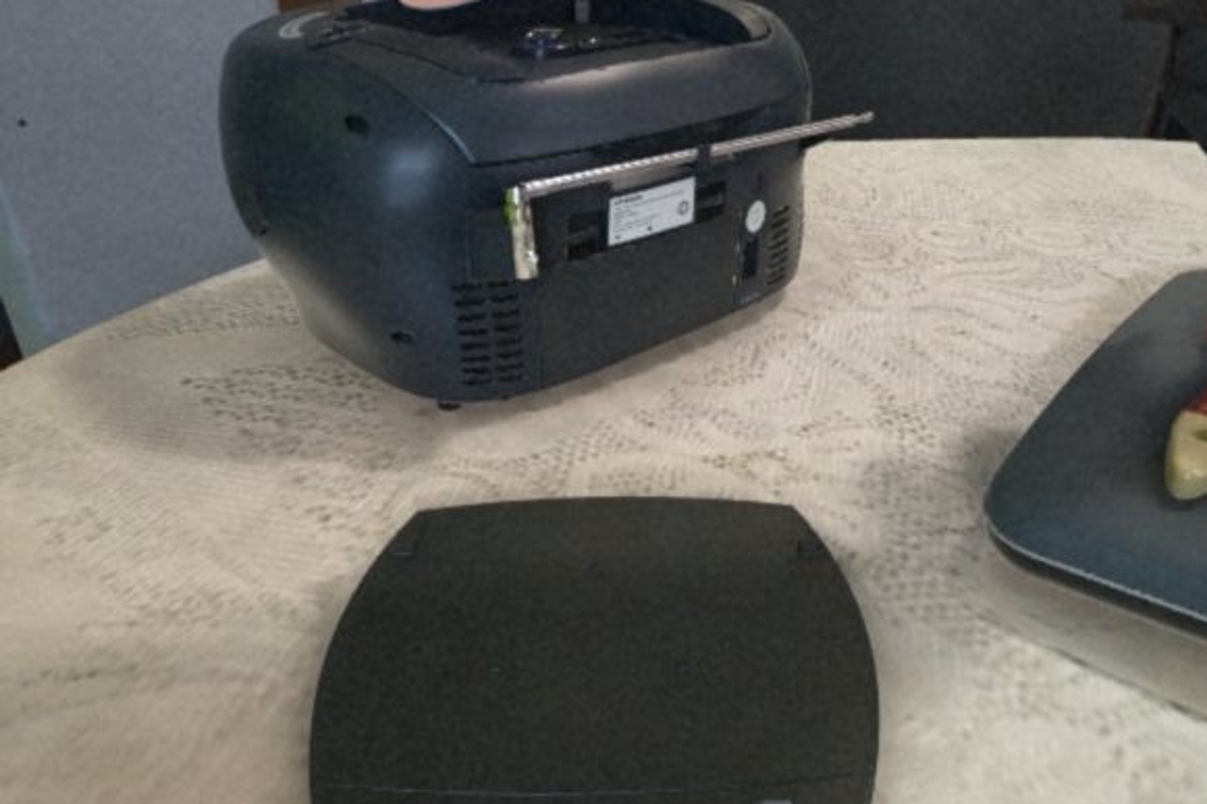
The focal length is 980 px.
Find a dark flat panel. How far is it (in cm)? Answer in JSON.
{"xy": [701, 751], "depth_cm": 24.0}
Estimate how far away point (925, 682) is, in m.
0.275
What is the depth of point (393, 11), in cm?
45.8
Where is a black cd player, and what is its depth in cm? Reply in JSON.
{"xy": [682, 98], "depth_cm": 39.9}
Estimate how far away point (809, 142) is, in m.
0.466
